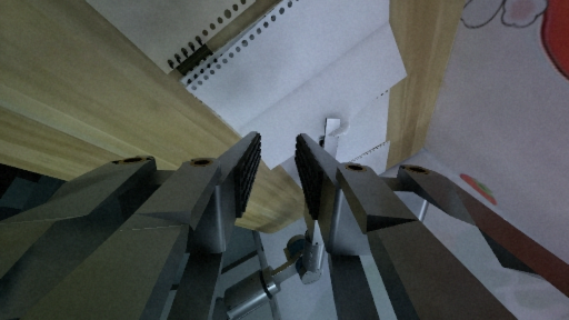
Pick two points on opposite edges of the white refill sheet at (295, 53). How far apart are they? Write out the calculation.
True size ≈ 17.6 cm
Edges: (263, 17), (353, 118)
Size in pixels = √((353 − 263)² + (118 − 17)²) = 135 px
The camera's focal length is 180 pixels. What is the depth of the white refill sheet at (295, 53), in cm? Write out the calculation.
Distance = focal length × true size / size in pixels = 180 × 17.6 / 135 = 23.5 cm
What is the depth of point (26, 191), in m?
1.014
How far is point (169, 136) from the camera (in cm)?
25.5
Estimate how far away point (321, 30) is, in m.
0.214
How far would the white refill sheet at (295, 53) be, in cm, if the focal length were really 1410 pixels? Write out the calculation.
Distance = focal length × true size / size in pixels = 1410 × 17.6 / 135 = 183.8 cm
